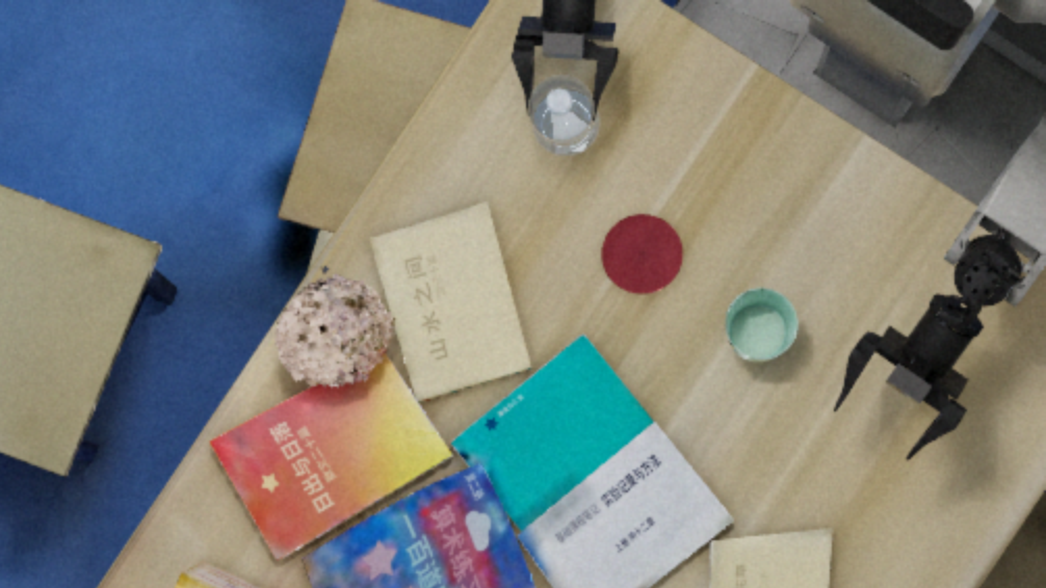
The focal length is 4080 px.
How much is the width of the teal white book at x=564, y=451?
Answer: 0.4 feet
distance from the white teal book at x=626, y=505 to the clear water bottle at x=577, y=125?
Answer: 1.5 feet
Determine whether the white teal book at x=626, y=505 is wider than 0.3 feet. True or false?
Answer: true
